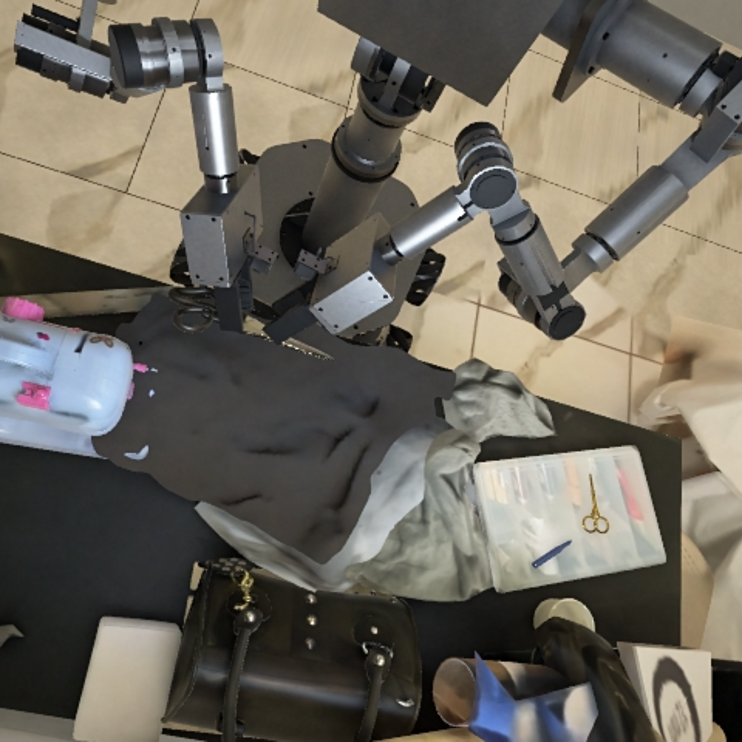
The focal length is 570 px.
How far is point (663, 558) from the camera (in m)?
0.896
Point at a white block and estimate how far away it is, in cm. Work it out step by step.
Position in the image: (132, 659)
Endpoints: (86, 673), (169, 690)
Size in the image = sqrt((169 - 86)^2 + (690 - 673)^2) = 85 px
Actual size ≈ 9.7 cm
Depth = focal length * actual size / size in the image = 570 * 9.7 / 85 = 65.0 cm
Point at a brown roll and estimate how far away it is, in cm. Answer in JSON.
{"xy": [459, 691], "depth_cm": 63.4}
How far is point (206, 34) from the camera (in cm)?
51.2
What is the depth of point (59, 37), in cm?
67.1
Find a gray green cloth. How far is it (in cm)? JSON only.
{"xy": [453, 534], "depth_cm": 81.7}
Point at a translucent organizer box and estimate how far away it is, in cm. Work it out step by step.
Position in the image: (521, 520)
Endpoints: (557, 454), (579, 577)
Size in the image = sqrt((579 - 557)^2 + (577 - 454)^2) = 125 px
Actual size ≈ 18.4 cm
Depth = focal length * actual size / size in the image = 570 * 18.4 / 125 = 83.9 cm
